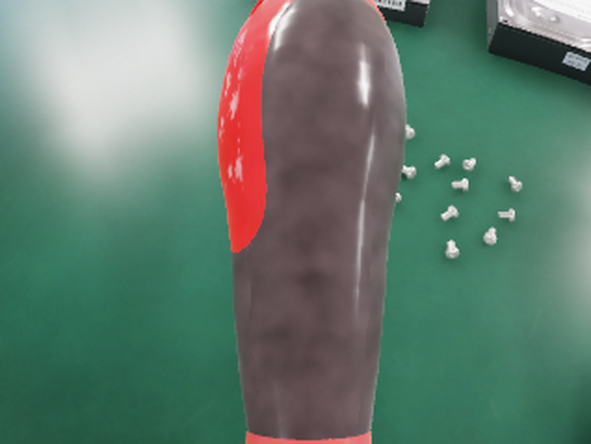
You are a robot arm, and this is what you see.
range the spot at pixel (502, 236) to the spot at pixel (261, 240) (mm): 140
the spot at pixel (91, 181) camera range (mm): 198
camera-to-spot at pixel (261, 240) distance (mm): 65
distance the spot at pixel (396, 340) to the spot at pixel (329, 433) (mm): 102
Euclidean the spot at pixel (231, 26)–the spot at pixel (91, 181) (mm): 120
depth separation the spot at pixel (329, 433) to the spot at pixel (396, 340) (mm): 96
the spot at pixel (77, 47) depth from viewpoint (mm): 255
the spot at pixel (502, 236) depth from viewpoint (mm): 173
